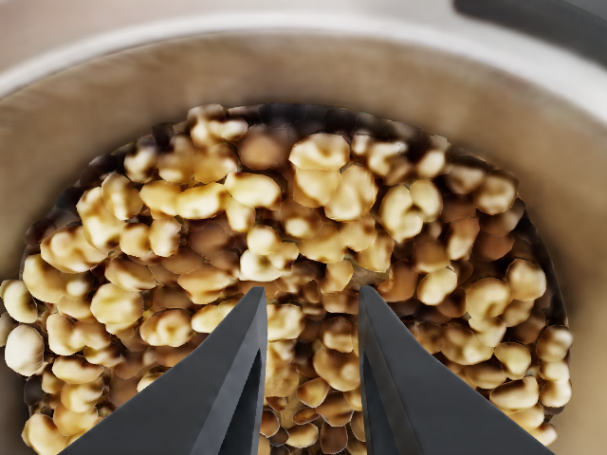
closest to fingertips between the spot at 301,220 and the spot at 7,352 ... The spot at 301,220.
jaw tip to the spot at 115,390 distance ... 13.0 cm.
